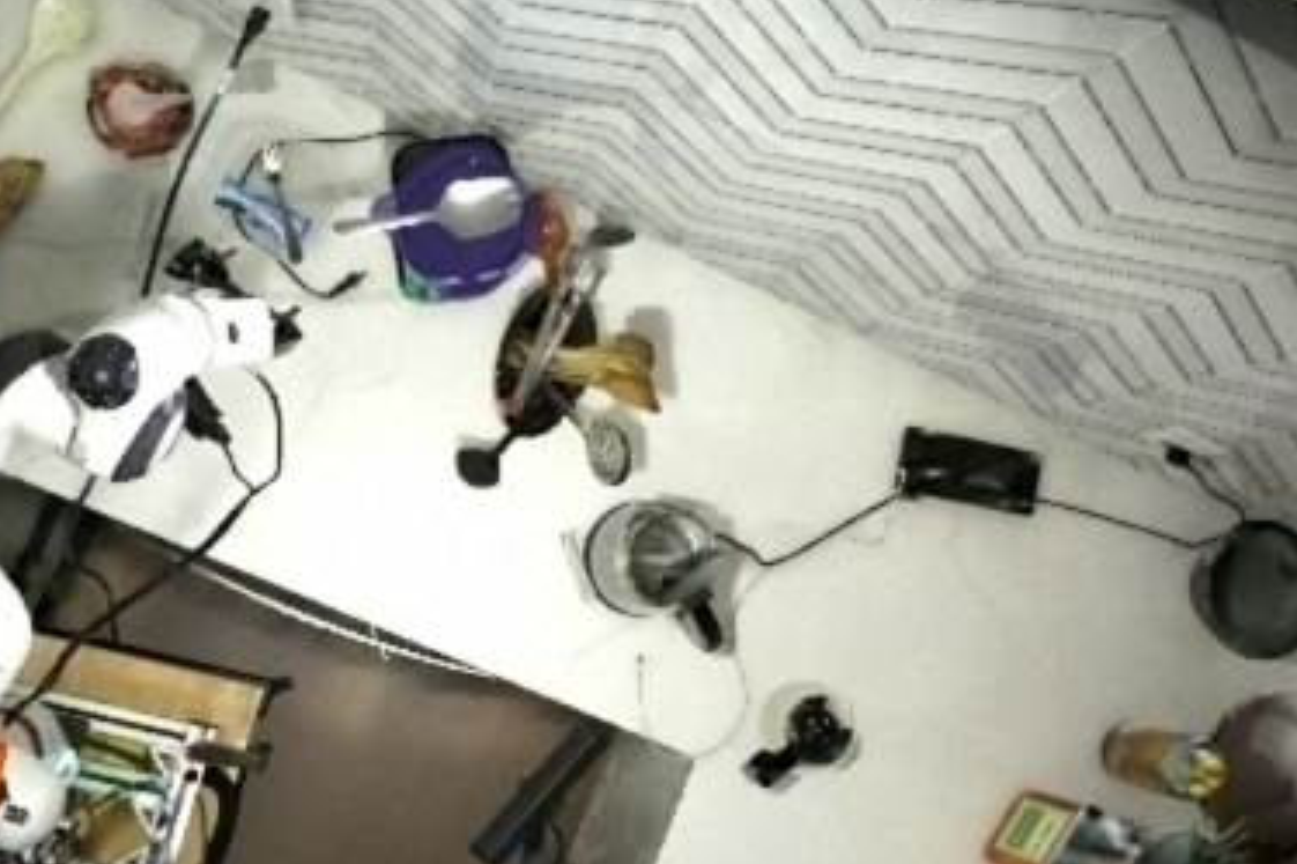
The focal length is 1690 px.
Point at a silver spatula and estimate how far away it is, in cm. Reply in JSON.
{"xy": [469, 199], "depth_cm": 206.6}
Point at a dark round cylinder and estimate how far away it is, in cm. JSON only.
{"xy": [1267, 584], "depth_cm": 253.5}
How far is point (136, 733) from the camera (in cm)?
228.0
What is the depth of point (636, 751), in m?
2.841
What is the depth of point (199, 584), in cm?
303.6
